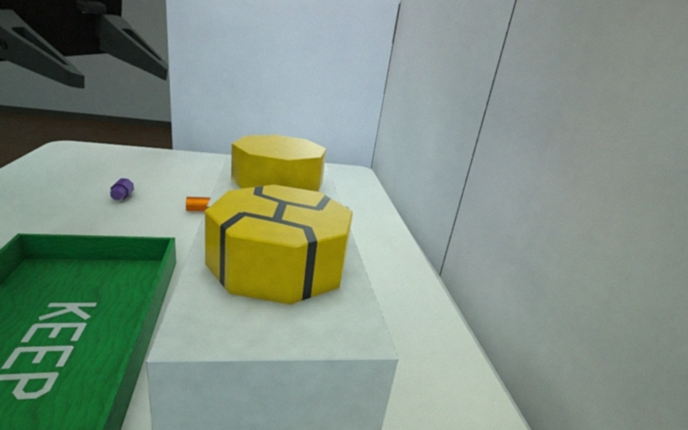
the patterned yellow cap near 267,227 depth estimate: 100 millimetres
depth to pixel 647,297: 223 millimetres
distance camera to pixel 259,210: 109 millimetres
pixel 631,366 camera depth: 230 millimetres
